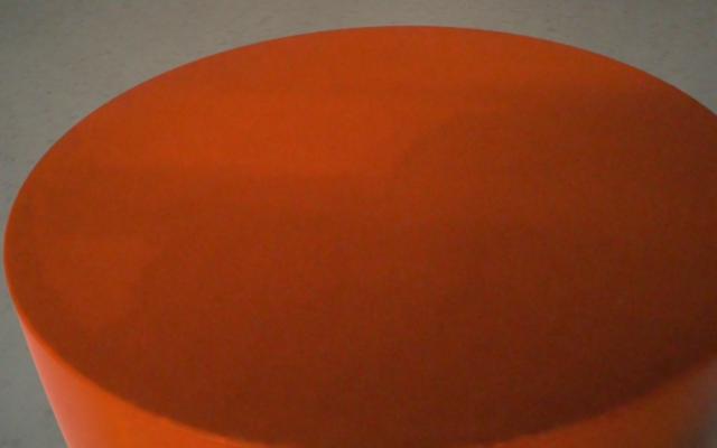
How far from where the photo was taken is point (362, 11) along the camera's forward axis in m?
0.344

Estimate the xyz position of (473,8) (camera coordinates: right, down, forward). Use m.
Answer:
(0.057, -0.107, 0.336)

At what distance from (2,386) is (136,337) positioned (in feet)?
0.548

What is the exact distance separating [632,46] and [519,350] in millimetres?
293

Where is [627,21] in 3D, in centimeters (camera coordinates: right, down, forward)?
(12.3, -9.2, 30.9)

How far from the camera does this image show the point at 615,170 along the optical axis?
0.145 feet

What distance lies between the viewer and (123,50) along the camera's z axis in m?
0.332

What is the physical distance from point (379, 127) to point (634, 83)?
2.1 cm

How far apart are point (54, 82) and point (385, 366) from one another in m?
0.322

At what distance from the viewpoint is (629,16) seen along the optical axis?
31.4cm

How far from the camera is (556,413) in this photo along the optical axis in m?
0.029

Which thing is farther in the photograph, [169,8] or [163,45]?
[169,8]

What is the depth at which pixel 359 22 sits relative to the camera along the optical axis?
1.096 feet

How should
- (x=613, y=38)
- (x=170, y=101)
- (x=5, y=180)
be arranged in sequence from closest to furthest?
1. (x=170, y=101)
2. (x=5, y=180)
3. (x=613, y=38)

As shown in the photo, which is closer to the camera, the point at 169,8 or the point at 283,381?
the point at 283,381

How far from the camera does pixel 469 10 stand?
334 millimetres

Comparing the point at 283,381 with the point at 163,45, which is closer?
the point at 283,381

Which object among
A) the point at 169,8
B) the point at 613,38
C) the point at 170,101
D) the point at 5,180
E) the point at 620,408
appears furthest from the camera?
the point at 169,8

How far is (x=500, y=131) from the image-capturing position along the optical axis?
0.049 m

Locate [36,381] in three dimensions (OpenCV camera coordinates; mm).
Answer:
(-84, 41, 176)

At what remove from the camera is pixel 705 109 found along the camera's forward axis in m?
0.050

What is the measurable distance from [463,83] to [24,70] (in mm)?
324
